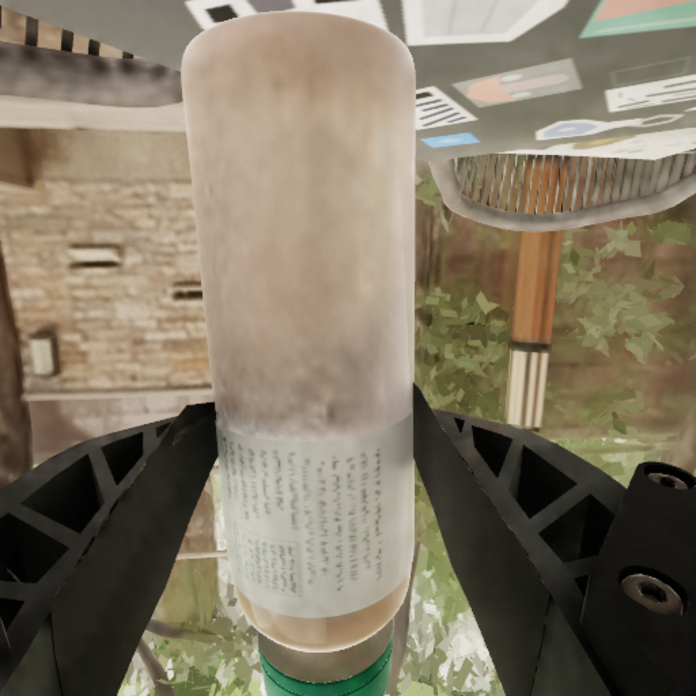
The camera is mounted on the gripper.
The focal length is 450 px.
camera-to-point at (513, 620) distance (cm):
6.1
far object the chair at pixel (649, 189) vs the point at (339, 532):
chair at pixel (649, 189)
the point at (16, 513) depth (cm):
6.5
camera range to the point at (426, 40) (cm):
15.2
